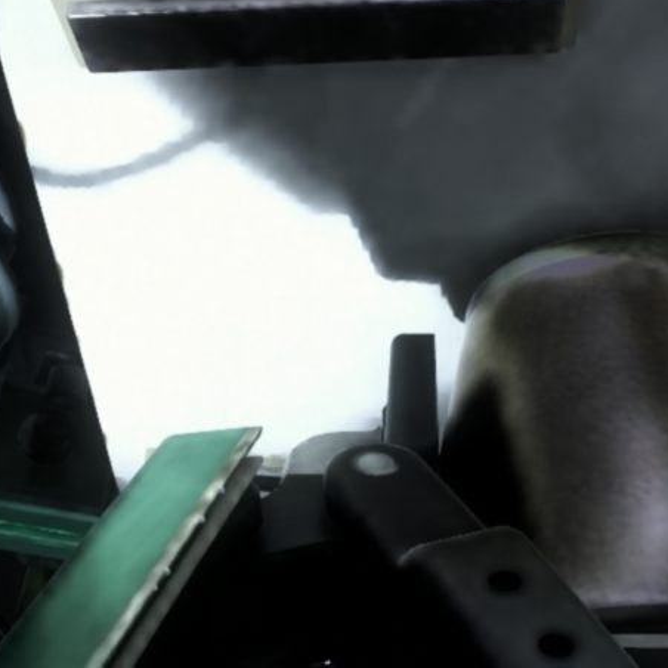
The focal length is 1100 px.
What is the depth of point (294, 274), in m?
0.176
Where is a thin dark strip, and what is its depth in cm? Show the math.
Position in the image: (254, 11)
Opposite edges: (62, 26), (580, 4)
Span in the image = √((580 − 62)² + (26 − 4)²) = 518 px
Physical span ≈ 5.9 cm
Depth = focal length × physical span / span in the image = 1100 × 5.9 / 518 = 12.5 cm
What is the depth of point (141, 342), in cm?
19.3
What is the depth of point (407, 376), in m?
0.148
